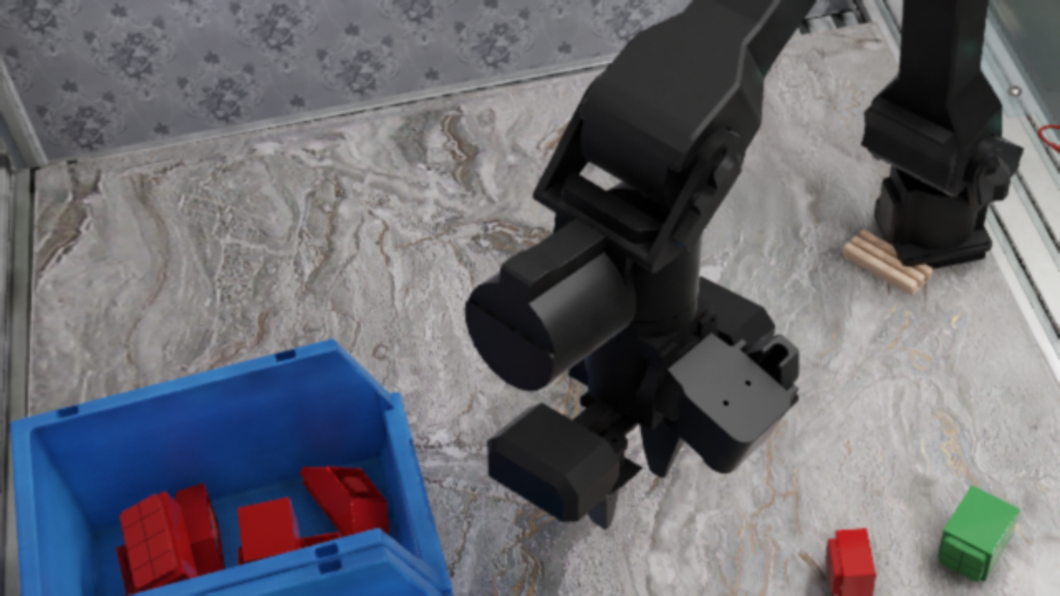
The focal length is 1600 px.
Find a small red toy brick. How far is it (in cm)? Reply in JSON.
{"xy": [858, 565], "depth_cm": 94.1}
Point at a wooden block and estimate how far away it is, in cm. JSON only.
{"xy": [863, 247], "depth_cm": 112.6}
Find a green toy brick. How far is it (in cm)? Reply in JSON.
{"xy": [969, 543], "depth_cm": 94.3}
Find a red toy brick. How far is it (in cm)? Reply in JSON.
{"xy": [360, 507], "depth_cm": 99.0}
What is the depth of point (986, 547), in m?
0.94
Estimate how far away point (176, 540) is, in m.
0.94
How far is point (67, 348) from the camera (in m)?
1.14
